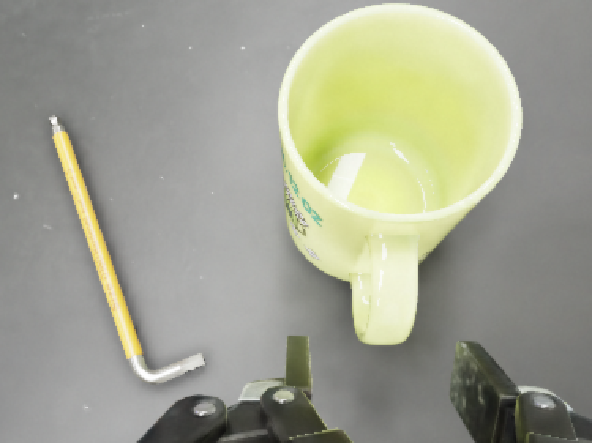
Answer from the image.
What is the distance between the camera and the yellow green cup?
Around 0.231 m
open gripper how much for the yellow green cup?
Around 0.076 m
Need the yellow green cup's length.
Around 0.116 m
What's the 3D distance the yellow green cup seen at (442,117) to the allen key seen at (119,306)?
Around 0.179 m
